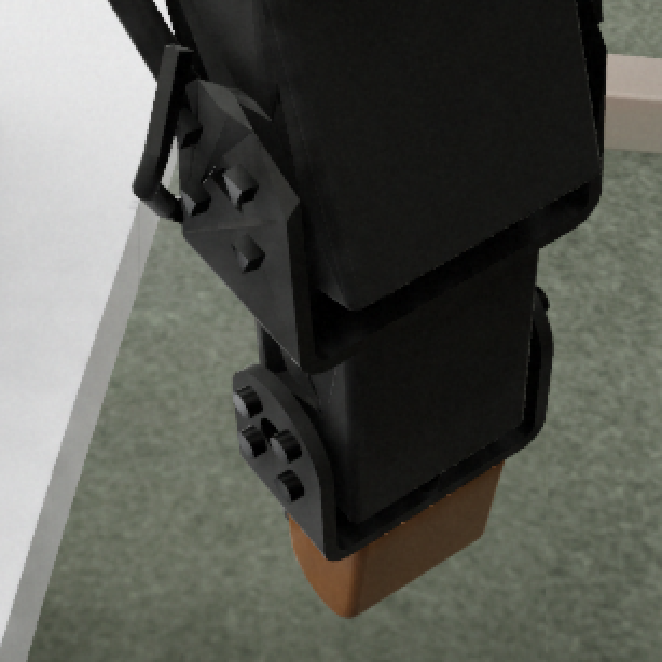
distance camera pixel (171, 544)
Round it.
About 110 centimetres.
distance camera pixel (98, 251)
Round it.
About 34 centimetres.
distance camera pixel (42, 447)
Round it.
About 30 centimetres.
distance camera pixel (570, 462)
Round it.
About 118 centimetres.
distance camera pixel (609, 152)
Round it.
About 144 centimetres.
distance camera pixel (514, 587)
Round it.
About 110 centimetres.
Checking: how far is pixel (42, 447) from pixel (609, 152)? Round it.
It's about 119 centimetres.
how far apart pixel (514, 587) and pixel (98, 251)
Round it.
I'd say 80 centimetres.
